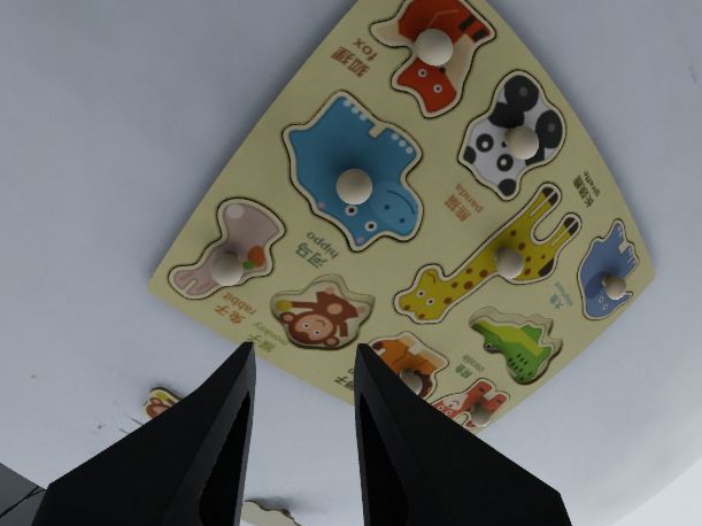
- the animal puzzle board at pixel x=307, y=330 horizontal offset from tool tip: Right 0.001 m.
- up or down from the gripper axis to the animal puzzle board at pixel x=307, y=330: Down.
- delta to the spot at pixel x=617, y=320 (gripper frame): Right 0.200 m, down 0.041 m, forward 0.060 m.
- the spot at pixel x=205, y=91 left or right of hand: Left.
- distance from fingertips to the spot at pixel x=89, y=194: 0.113 m.
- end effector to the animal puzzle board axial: 0.054 m.
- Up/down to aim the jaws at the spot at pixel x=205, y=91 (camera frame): Up.
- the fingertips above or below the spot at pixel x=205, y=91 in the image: Below.
